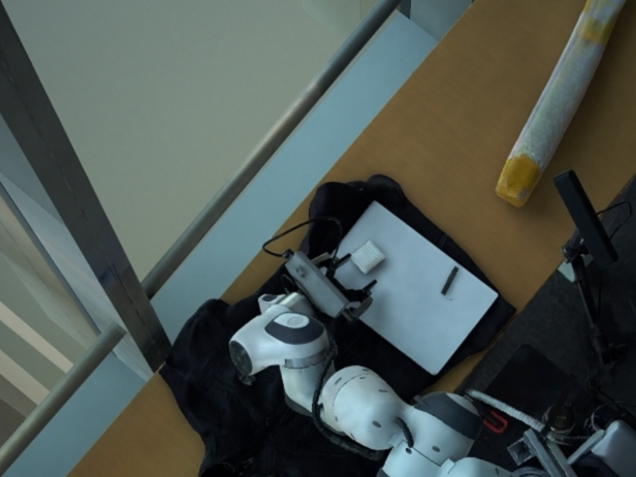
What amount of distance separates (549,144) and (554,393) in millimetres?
474

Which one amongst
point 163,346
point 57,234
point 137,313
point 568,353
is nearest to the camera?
point 57,234

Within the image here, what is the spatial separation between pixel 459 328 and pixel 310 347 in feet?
1.29

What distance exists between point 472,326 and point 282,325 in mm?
440

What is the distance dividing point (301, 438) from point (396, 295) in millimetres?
327

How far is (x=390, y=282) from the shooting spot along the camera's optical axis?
4.37 metres

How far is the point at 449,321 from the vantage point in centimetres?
434.6

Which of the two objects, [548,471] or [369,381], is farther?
[548,471]

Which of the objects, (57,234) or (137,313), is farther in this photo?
(137,313)

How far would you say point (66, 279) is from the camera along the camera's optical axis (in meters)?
4.17

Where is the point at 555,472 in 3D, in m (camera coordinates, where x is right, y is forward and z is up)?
(0.441, 4.251, -0.433)

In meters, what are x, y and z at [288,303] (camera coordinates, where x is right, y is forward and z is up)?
(-0.054, 4.189, -0.118)

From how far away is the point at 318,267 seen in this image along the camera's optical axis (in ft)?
14.20

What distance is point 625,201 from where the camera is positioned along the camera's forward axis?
3.87 m

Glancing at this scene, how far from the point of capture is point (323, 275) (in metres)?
4.18

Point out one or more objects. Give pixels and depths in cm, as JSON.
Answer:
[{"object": "yellow-ended long tube", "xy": [559, 115], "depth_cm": 437.1}]

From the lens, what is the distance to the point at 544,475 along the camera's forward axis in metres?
4.26

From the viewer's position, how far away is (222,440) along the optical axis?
426.9cm
